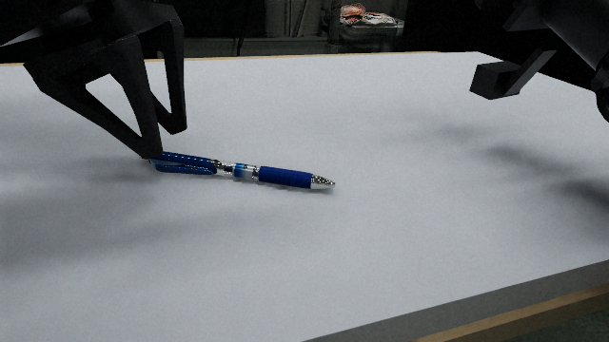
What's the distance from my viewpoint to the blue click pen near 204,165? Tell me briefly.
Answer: Its depth is about 32.2 cm.
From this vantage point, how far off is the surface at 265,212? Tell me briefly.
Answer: 28.7 cm.
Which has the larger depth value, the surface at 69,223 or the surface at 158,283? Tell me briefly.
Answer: The surface at 69,223 sits farther back.
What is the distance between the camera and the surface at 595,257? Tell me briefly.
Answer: It's about 26.5 cm away.
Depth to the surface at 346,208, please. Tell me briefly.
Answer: Estimated at 29.7 cm.
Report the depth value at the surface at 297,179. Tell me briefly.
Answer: Somewhere near 31.1 cm.
